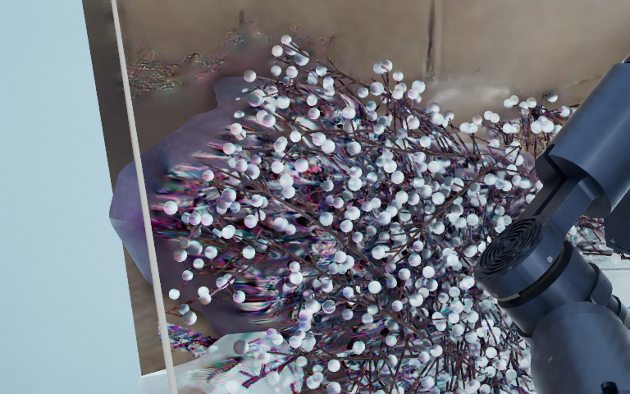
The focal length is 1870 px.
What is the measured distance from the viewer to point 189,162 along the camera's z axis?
6.225 feet

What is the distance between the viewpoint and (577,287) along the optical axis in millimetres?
1432

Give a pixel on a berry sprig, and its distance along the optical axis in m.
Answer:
(367, 317), 1.867 m

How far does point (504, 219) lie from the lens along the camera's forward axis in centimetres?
196.8

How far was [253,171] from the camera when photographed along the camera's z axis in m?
1.841

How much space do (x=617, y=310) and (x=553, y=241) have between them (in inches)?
3.26

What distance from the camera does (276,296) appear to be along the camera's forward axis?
6.211 ft

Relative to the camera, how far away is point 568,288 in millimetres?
1428

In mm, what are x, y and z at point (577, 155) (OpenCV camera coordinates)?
(204, -32, 1452)

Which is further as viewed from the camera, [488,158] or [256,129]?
[488,158]

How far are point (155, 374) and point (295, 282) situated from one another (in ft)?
0.586

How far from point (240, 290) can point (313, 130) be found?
18.5cm

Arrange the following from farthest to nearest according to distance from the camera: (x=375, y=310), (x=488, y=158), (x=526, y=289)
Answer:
(x=488, y=158), (x=375, y=310), (x=526, y=289)

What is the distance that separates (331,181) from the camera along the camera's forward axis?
1.852 meters

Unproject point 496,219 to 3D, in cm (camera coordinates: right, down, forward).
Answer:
(19.1, 2.4, 196.3)

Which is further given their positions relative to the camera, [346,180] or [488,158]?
[488,158]

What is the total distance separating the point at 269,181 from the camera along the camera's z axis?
189.2cm

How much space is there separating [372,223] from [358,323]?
10.4cm
